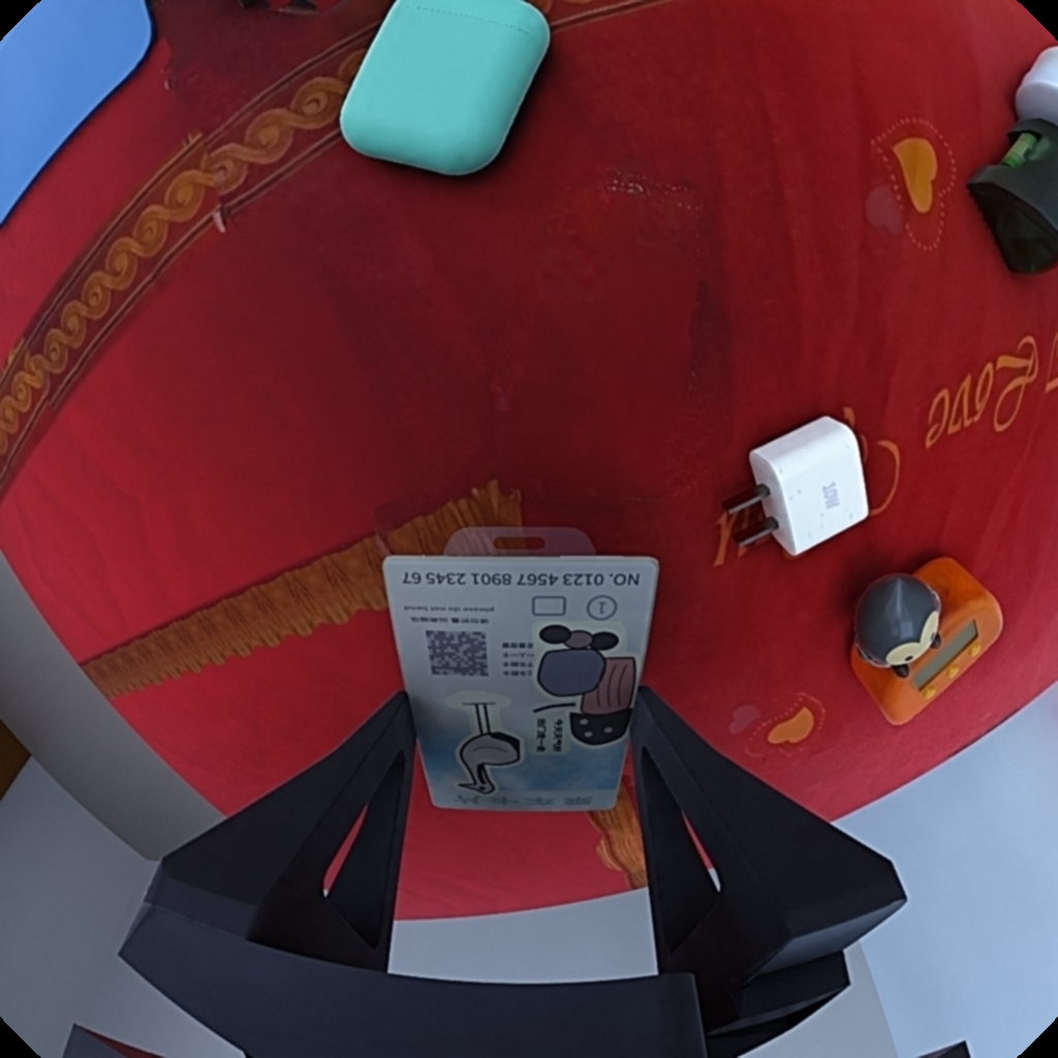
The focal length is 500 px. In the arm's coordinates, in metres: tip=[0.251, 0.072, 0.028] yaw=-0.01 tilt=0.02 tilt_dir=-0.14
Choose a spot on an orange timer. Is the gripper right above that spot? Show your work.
Orange timer: at (899, 646)
Going straight down, the gripper lands at: (520, 586)
Offset right in the picture ≈ 0.124 m
Offset up in the picture ≈ 0.000 m
Picture right, in the arm's axes = (cos(yaw), sin(yaw)) = (cos(-0.01), sin(-0.01)) = (1.000, -0.010)
Picture up, in the arm's axes = (-sin(yaw), cos(yaw)) = (0.010, 1.000)
Move = offset right × picture right + offset up × picture up = 0.124 × (1.000, -0.010) + 0.000 × (0.010, 1.000) = (0.124, -0.001) m
New position = tip + move = (0.251, 0.072) + (0.124, -0.001) = (0.375, 0.071) m
Length of the move = √(0.124² + (-0.001)²) = 0.124 m
Lined up (within 0.02 m)? 0.124 ≥ 0.02, so no
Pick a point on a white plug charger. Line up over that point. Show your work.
White plug charger: at (802, 484)
Going straight down, the gripper lands at: (520, 586)
Offset right in the picture ≈ 0.083 m
Offset up in the picture ≈ 0.046 m
Picture right, in the arm's axes = (cos(yaw), sin(yaw)) = (cos(-0.01), sin(-0.01)) = (1.000, -0.010)
Picture up, in the arm's axes = (-sin(yaw), cos(yaw)) = (0.010, 1.000)
Move = offset right × picture right + offset up × picture up = 0.083 × (1.000, -0.010) + 0.046 × (0.010, 1.000) = (0.083, 0.045) m
New position = tip + move = (0.251, 0.072) + (0.083, 0.045) = (0.334, 0.117) m
Length of the move = √(0.083² + 0.045²) = 0.094 m
Lined up before the move (within 0.02 m)? 0.094 ≥ 0.02, so no
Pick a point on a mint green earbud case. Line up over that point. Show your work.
Mint green earbud case: at (452, 112)
Going straight down, the gripper lands at: (520, 586)
Offset right in the picture ≈ -0.015 m
Offset up in the picture ≈ 0.140 m
Picture right, in the arm's axes = (cos(yaw), sin(yaw)) = (cos(-0.01), sin(-0.01)) = (1.000, -0.010)
Picture up, in the arm's axes = (-sin(yaw), cos(yaw)) = (0.010, 1.000)
Move = offset right × picture right + offset up × picture up = -0.015 × (1.000, -0.010) + 0.140 × (0.010, 1.000) = (-0.014, 0.140) m
New position = tip + move = (0.251, 0.072) + (-0.014, 0.140) = (0.237, 0.212) m
Length of the move = √((-0.014)² + 0.140²) = 0.141 m
Lined up before the move (within 0.02 m)? 0.141 ≥ 0.02, so no
